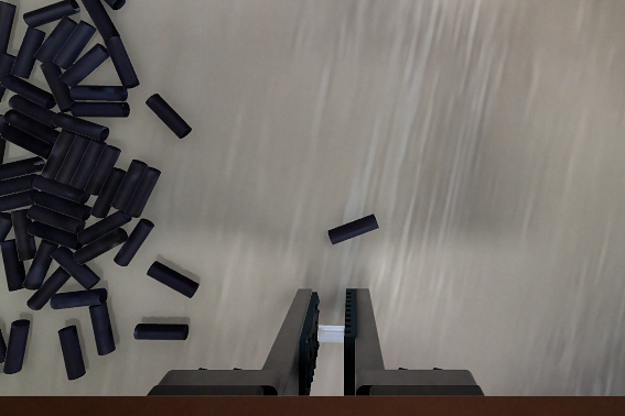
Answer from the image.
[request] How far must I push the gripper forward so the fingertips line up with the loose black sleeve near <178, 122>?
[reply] 0.007 metres.
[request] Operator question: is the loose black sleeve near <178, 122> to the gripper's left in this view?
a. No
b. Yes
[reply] b
